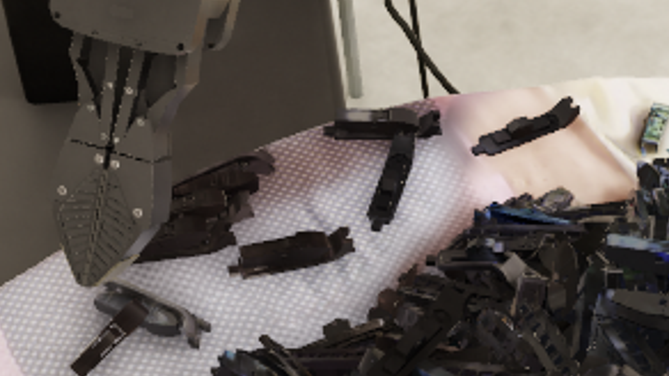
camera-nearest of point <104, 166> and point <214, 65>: point <104, 166>
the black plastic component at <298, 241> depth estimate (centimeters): 85.0
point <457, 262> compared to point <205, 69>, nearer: point <457, 262>
